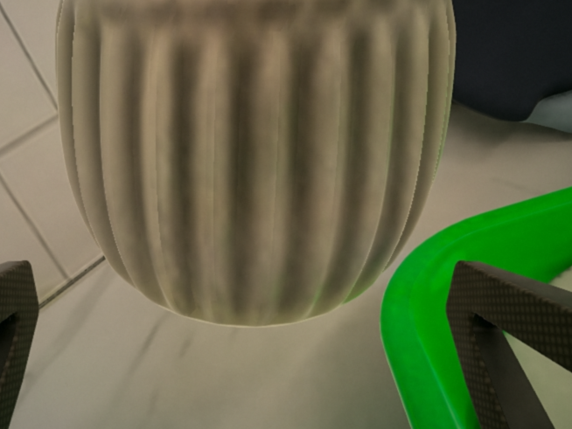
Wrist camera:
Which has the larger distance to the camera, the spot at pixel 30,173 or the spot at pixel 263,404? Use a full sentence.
Of the spot at pixel 30,173 and the spot at pixel 263,404, the more distant from the viewpoint is the spot at pixel 30,173.
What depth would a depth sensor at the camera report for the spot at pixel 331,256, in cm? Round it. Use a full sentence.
The estimated depth of the spot at pixel 331,256 from the camera is 12 centimeters.
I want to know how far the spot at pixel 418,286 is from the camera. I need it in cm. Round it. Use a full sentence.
By my estimate, the spot at pixel 418,286 is 26 centimeters from the camera.
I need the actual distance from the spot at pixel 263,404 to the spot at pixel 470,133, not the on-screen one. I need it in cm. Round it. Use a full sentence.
The spot at pixel 263,404 and the spot at pixel 470,133 sit about 31 centimeters from each other.
